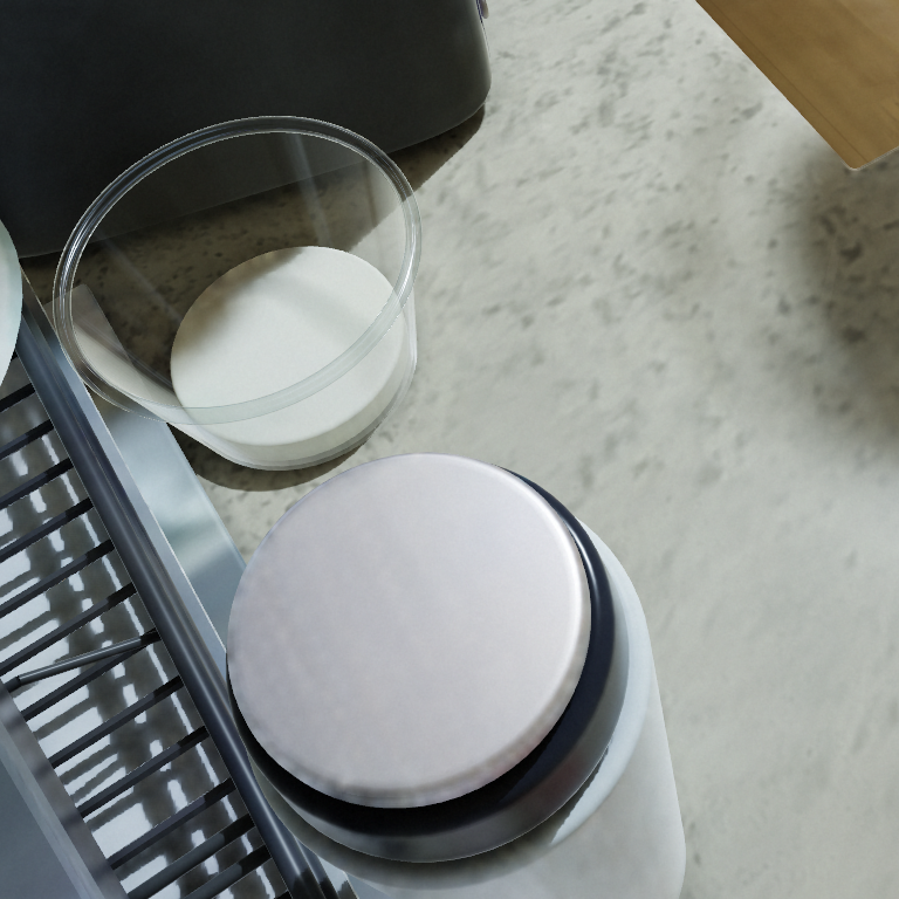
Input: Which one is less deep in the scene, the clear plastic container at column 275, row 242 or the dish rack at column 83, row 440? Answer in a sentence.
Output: Between the clear plastic container at column 275, row 242 and the dish rack at column 83, row 440, the lens is nearest to the dish rack.
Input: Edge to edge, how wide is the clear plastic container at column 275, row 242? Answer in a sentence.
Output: For the clear plastic container at column 275, row 242, the width is 0.132 meters.
